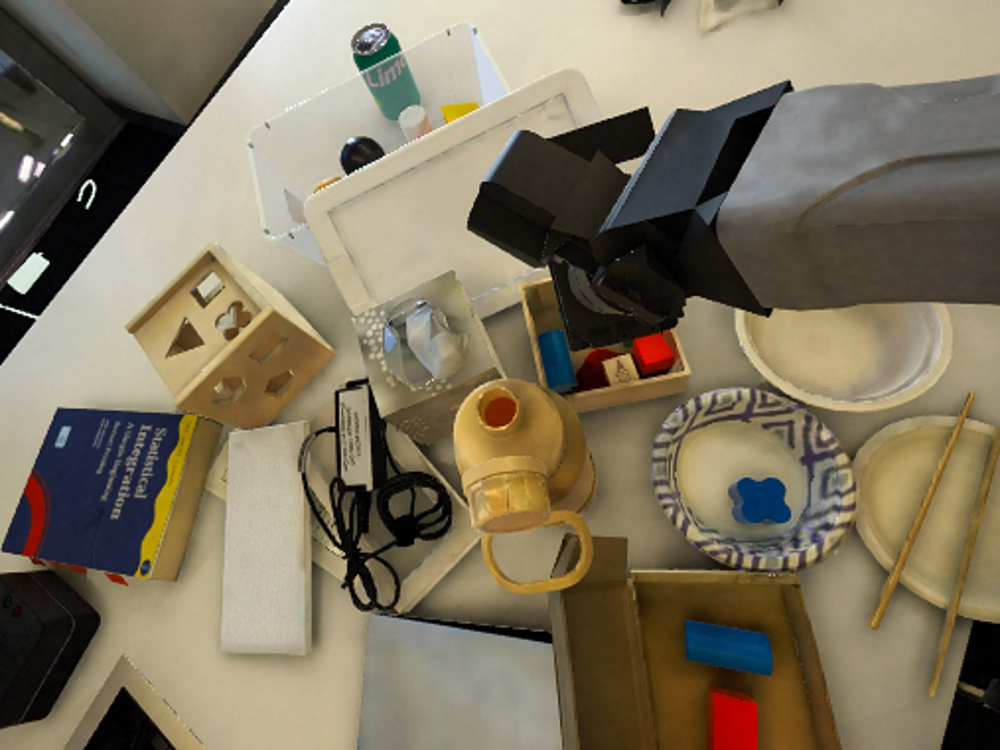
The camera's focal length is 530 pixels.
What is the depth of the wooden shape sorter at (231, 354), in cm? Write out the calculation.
Actual size ≈ 19.6 cm
Edges: (163, 286), (285, 408)
Size in the image = √((285 − 163)² + (408 − 286)²) = 173 px
Depth = focal length × actual size / size in the image = 530 × 19.6 / 173 = 60.0 cm
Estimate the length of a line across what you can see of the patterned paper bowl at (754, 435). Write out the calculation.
Actual size ≈ 15.0 cm
Edges: (754, 389), (754, 571)
Size in the image = 571 − 389 = 182 px
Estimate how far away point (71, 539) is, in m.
0.62
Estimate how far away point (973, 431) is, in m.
0.43
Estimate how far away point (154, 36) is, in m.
1.79
